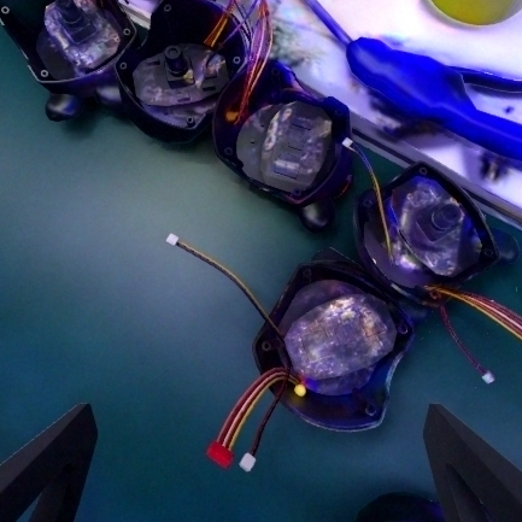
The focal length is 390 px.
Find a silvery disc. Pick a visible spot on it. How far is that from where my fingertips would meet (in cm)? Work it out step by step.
Where the fingertips would meet: pixel (260, 417), depth ≈ 11.6 cm
Silvery disc: pixel (340, 326), depth ≈ 22.6 cm
Forward = object depth − fingertip depth = 22.6 − 11.6 = 11.0 cm
Right of the fingertips ≈ 4.4 cm
Down from the fingertips ≈ -0.2 cm
Total distance = √(forward² + right² + down²) = √(11.0² + 4.4² + (-0.2)²) = 11.8 cm
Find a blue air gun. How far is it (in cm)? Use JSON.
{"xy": [441, 88], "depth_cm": 26.0}
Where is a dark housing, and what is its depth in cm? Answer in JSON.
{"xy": [374, 207], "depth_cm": 25.6}
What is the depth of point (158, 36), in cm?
27.7
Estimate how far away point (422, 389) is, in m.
0.245
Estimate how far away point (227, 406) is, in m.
0.243
